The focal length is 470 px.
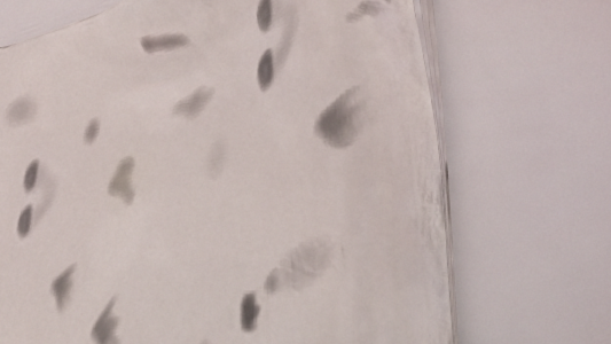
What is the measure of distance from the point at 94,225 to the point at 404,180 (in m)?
0.139

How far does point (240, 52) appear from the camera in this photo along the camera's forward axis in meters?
0.207

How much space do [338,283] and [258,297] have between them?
1.25 inches

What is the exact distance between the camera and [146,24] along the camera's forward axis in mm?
237

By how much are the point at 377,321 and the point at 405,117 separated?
74 millimetres

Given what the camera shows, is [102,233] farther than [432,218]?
Yes

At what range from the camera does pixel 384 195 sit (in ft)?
0.505

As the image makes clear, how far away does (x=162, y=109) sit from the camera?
0.221 metres

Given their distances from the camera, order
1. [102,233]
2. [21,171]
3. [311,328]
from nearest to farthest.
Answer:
[311,328] < [102,233] < [21,171]

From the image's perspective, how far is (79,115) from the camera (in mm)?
251

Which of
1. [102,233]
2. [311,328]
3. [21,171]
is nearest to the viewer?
[311,328]

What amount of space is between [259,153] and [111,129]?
8.9 cm

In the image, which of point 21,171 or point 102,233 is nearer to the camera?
point 102,233

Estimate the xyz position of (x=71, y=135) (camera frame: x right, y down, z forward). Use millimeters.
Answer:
(-108, -15, 248)

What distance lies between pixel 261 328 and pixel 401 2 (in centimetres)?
13.2

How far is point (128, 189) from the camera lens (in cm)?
21.5

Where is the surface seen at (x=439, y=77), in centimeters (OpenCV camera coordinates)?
(5.4, -3.7, 18.2)

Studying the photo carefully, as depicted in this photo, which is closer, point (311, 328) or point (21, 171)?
point (311, 328)

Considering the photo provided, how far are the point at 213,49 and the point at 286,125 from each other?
0.064 m

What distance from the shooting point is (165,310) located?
0.178 m

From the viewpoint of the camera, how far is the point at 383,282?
138 millimetres

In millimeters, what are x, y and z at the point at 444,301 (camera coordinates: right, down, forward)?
(46, 42, 144)

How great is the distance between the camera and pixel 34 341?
0.210 m
